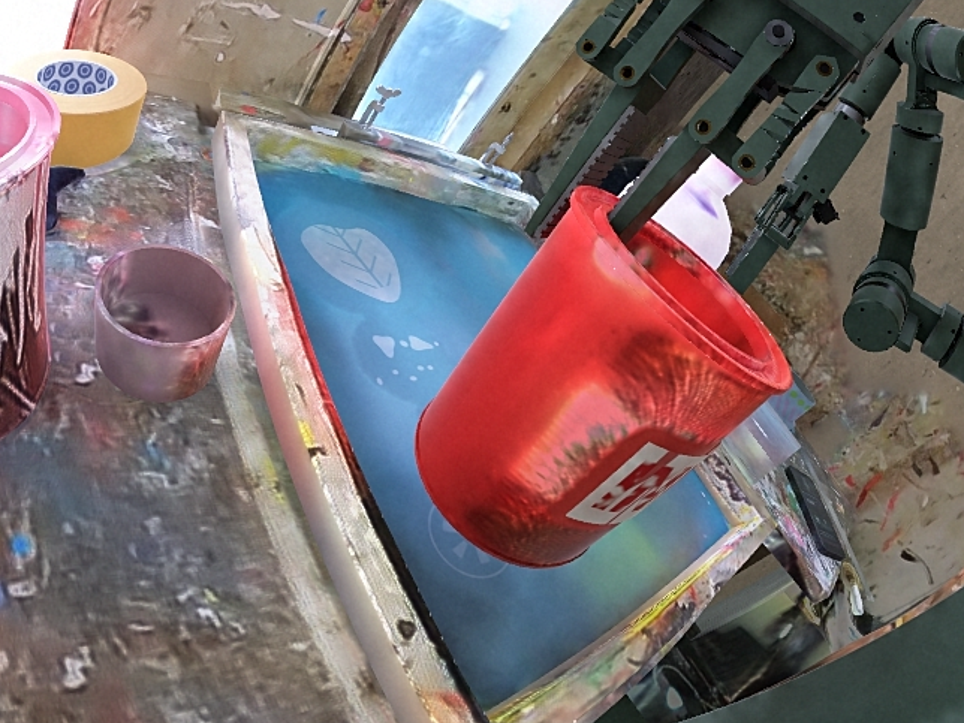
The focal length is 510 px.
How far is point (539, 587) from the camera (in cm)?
30.7
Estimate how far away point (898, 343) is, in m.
0.472
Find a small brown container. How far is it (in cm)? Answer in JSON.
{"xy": [147, 354], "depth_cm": 19.5}
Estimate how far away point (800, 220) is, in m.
0.488
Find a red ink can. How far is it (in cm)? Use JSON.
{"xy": [533, 463], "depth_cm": 18.7}
